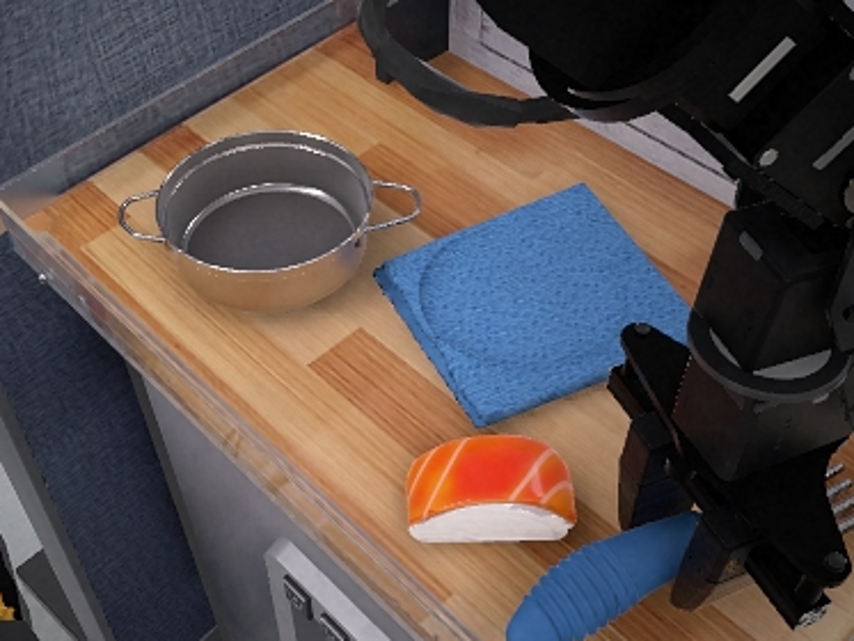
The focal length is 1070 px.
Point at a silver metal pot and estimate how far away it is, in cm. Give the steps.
Location: (243, 243)
Opposite edges: (188, 285), (339, 144)
Apparent size = √((339 - 188)² + (285 - 144)²) = 207 px
Physical size ≈ 10.2 cm
Distance from the camera = focal length · physical size / apparent size = 1070 · 10.2 / 207 = 52.7 cm
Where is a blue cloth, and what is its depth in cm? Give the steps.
Location: (500, 346)
Opposite edges: (421, 349), (649, 258)
Apparent size = √((649 - 421)² + (349 - 258)²) = 245 px
Physical size ≈ 11.5 cm
Distance from the camera = focal length · physical size / apparent size = 1070 · 11.5 / 245 = 50.2 cm
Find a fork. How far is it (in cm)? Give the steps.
Location: (598, 589)
Opposite edges: (581, 546), (627, 610)
Apparent size = √((627 - 581)² + (610 - 546)²) = 79 px
Physical size ≈ 2.5 cm
Distance from the camera = focal length · physical size / apparent size = 1070 · 2.5 / 79 = 33.9 cm
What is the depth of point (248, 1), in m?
0.57
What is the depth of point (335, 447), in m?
0.43
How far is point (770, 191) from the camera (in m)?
0.22
